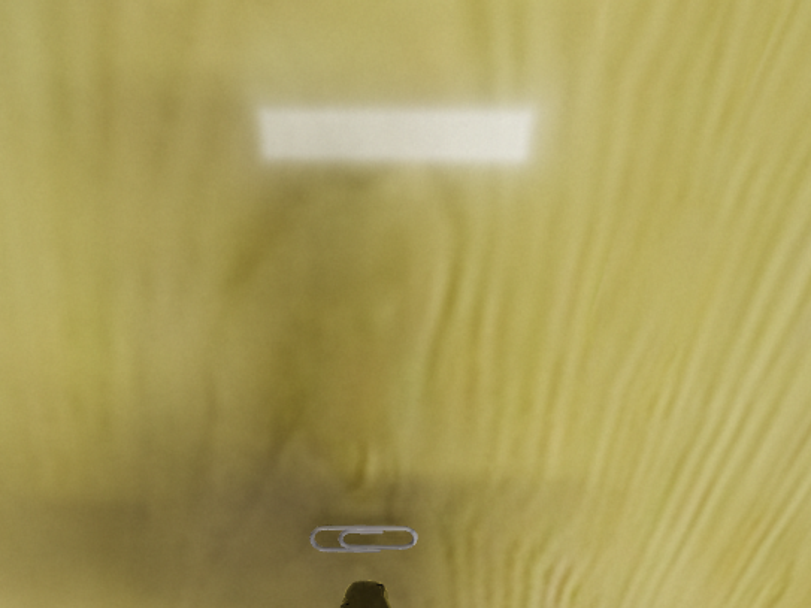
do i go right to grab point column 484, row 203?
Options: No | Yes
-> Yes
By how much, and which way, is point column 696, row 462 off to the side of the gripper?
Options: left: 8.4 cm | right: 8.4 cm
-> right: 8.4 cm
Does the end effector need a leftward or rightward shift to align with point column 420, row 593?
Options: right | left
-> right
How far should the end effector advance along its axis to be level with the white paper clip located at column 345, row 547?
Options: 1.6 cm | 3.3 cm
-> 1.6 cm
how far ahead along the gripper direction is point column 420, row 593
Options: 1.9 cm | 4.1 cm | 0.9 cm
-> 1.9 cm
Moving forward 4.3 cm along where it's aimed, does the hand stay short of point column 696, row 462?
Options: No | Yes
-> No
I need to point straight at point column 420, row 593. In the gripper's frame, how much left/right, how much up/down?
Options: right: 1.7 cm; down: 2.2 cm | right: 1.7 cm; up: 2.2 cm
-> right: 1.7 cm; down: 2.2 cm
